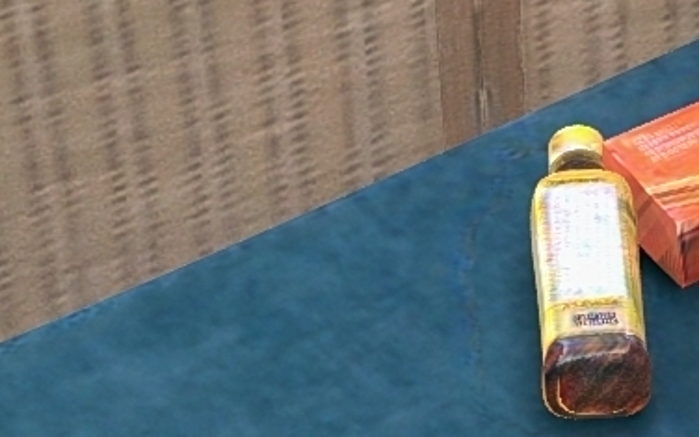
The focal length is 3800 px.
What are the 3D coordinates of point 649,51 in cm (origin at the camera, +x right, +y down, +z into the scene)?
(24.2, -13.5, 306.3)

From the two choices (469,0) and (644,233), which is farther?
(469,0)

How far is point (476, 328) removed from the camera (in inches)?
87.77

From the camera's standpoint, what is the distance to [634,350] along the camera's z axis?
213.1 centimetres

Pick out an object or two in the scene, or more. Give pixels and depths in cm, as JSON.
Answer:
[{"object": "yellow bottle", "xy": [597, 382], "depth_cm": 214.3}]

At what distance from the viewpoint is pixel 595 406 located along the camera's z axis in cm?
215.6

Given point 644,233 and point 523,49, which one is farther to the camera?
point 523,49

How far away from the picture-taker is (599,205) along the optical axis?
2211 millimetres

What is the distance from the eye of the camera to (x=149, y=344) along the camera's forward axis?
223.6 centimetres

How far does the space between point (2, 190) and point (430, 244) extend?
2.543 ft

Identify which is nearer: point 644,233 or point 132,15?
point 644,233

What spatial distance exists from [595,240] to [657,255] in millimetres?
77

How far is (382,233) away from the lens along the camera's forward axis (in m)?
2.295

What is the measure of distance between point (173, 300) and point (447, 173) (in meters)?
0.194

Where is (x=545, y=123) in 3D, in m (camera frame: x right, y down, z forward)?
(0.122, -0.059, 2.360)

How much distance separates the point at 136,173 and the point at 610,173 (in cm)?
84.8

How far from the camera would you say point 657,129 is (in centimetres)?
227.1

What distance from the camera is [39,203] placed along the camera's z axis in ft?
9.873
